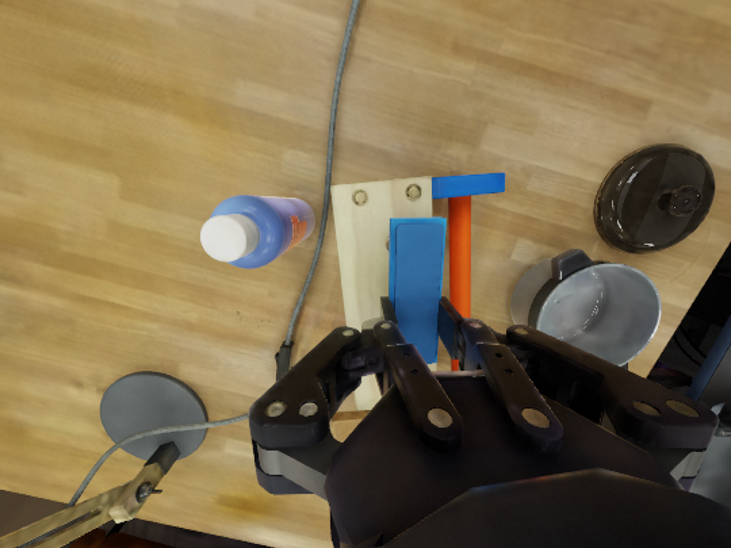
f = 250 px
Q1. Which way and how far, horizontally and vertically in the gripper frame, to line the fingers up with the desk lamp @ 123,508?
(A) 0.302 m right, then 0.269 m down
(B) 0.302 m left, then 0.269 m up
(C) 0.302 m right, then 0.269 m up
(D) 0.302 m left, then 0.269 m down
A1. D

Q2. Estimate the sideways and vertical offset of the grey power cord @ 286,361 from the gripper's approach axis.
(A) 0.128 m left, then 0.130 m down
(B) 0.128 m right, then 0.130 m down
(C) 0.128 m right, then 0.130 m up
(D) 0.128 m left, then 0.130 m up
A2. A

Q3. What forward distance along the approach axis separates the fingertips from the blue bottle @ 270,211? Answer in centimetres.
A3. 0.9 cm

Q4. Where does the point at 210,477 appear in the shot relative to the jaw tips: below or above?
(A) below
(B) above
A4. A

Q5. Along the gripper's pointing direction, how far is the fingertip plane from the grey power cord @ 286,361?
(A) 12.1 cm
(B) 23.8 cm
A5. A

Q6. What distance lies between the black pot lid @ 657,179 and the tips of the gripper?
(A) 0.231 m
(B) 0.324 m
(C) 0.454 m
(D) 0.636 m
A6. B

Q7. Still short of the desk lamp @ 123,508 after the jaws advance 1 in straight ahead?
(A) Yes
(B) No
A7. A

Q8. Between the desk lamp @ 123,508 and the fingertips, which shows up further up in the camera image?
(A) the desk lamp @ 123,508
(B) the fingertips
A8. B

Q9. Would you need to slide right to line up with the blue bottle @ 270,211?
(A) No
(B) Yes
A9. A

